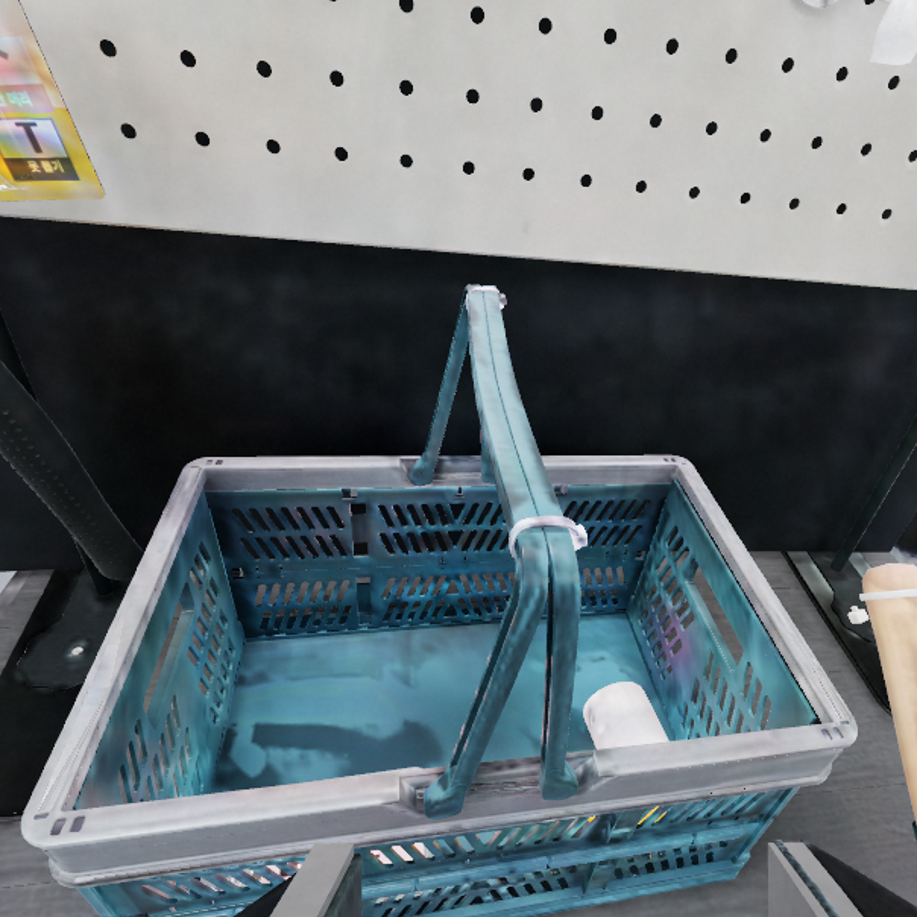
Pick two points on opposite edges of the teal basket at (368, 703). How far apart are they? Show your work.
Real span ≈ 34.5 cm
Opposite edges: (91, 906), (719, 506)
Span in the image = √((719 - 91)² + (906 - 506)²) = 745 px
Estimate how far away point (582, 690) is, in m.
0.414
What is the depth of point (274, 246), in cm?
33.4
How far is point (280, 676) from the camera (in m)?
0.394
